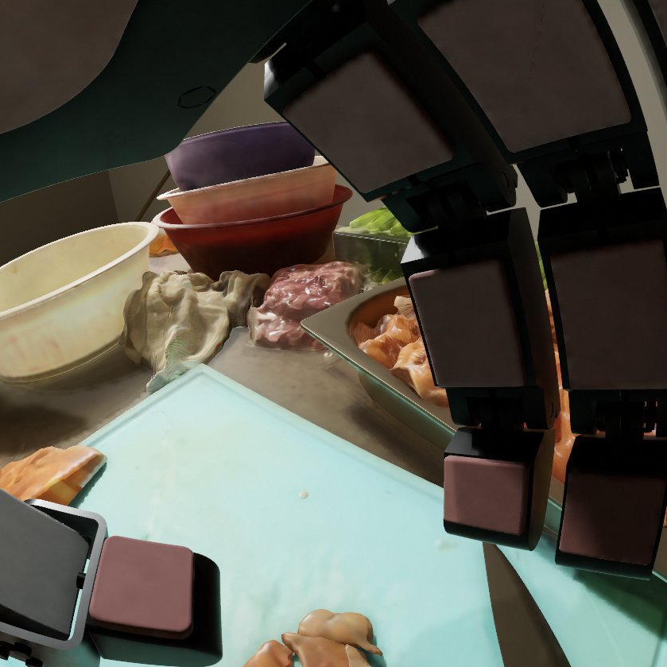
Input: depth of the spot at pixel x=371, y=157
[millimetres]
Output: 71
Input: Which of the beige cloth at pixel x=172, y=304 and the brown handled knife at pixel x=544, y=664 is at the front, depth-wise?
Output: brown handled knife
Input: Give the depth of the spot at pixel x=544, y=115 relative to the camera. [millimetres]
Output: 49
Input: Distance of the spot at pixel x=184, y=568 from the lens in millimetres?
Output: 65
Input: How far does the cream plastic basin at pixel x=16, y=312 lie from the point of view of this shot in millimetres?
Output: 300
